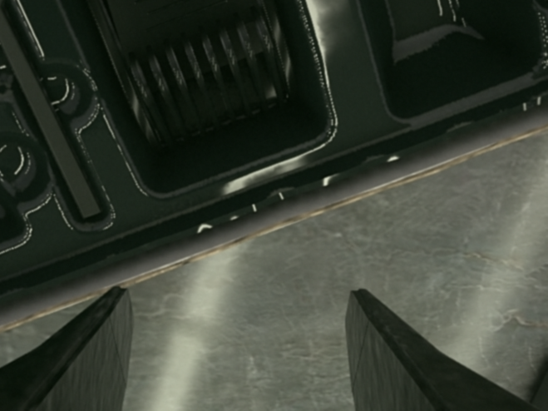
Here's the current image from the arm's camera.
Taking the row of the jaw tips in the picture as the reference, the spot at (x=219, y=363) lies below it.
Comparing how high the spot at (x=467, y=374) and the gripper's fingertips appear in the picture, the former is lower.
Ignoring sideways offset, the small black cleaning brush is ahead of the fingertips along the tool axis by 60 mm.
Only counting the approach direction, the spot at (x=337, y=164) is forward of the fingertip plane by 62 mm.
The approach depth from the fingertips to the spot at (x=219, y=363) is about 67 mm.
